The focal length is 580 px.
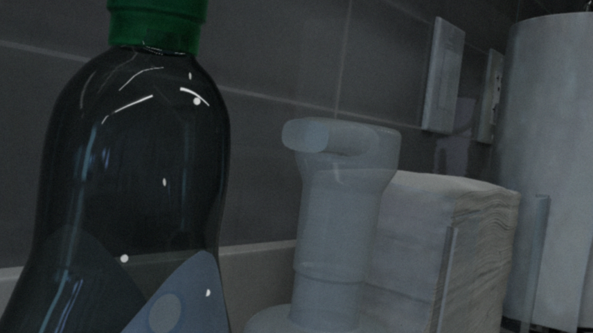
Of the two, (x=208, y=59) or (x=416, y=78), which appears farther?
(x=416, y=78)

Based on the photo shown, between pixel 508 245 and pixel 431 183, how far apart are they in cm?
20.6

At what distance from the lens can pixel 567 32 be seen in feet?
1.693

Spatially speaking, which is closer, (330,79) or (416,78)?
(330,79)

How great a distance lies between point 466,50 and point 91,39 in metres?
0.466

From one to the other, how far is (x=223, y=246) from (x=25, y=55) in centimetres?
17.4

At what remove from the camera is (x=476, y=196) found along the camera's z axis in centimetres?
36.4

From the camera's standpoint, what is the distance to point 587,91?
50.1 cm

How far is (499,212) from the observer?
432mm

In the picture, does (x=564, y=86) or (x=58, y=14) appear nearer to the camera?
(x=58, y=14)

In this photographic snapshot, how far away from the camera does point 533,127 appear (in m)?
0.537

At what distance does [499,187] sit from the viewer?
42.6 cm

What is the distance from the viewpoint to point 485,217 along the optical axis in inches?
15.67

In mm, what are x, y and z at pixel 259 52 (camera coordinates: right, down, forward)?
(-25, -76, 386)

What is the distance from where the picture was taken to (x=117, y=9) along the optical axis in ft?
0.550

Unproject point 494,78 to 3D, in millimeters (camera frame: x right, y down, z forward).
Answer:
(242, -108, 712)

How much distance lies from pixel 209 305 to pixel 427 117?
438 millimetres
